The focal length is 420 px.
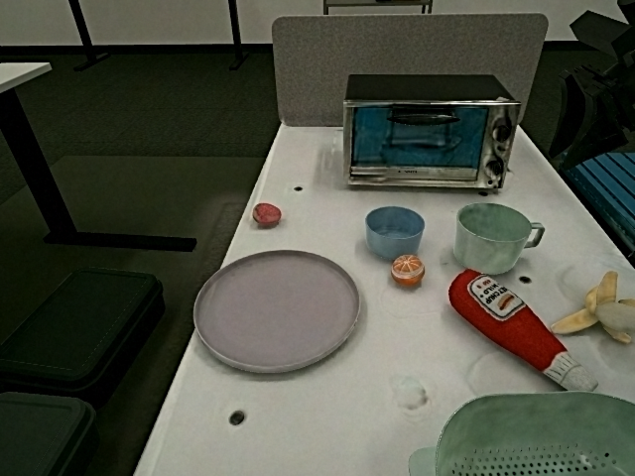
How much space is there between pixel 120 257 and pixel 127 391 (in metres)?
0.693

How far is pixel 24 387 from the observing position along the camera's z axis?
1133 millimetres

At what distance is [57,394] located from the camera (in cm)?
114.2

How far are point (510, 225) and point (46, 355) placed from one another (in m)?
1.230

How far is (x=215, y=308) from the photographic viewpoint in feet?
2.287

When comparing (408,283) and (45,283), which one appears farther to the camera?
(45,283)

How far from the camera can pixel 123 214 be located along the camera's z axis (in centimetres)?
203.2

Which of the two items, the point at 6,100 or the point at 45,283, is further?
the point at 45,283

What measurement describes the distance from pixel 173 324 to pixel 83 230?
82.2 centimetres

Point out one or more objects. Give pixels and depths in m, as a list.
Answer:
- green mug (505,232): 0.802 m
- halved orange toy (402,272): 0.719 m
- round plate (271,311): 0.688 m
- red plush ketchup bottle (474,298): 0.624 m
- blue round bowl (400,228): 0.864 m
- peeled toy banana (618,324): 0.597 m

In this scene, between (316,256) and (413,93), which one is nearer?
(316,256)

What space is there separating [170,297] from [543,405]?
1.360 meters

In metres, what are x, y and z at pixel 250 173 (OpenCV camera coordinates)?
(-0.377, -0.366, 2.357)

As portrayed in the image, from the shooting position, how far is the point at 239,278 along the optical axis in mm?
758

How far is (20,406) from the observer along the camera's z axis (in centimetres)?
103.9

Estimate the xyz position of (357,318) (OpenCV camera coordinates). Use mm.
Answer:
(63, 127, 659)

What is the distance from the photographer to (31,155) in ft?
5.222

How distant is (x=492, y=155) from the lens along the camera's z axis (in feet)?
3.076
